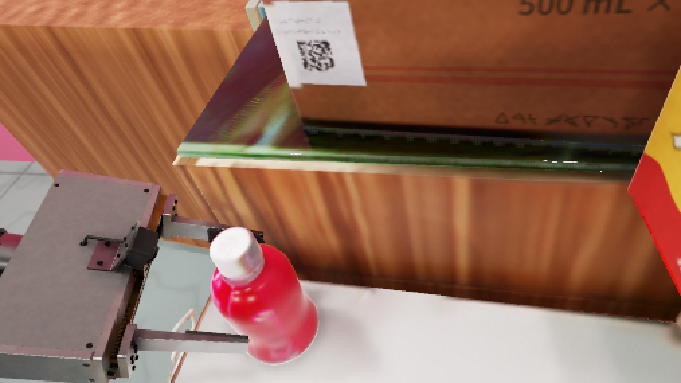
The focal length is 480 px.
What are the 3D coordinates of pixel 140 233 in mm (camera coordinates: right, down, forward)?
(-150, 31, 364)

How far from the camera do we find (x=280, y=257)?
39.9cm

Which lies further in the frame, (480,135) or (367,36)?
(480,135)

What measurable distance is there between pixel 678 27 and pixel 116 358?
16.65 inches

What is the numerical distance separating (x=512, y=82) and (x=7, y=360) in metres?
0.389

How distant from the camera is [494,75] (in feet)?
1.083

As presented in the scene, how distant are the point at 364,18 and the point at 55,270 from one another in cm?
29.0

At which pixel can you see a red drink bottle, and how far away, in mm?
(281,313), 391 mm

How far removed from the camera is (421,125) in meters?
0.385

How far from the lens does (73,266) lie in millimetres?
365

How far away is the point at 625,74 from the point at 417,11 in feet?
0.460

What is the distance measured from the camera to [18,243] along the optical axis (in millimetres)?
369

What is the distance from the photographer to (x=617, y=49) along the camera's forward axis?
290mm

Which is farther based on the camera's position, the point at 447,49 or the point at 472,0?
the point at 447,49

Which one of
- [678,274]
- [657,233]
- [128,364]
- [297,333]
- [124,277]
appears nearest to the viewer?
[678,274]

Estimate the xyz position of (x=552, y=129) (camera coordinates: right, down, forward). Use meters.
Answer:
(0.158, -0.046, 0.348)

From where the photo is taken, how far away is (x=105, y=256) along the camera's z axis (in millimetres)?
375

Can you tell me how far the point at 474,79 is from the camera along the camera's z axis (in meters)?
0.337
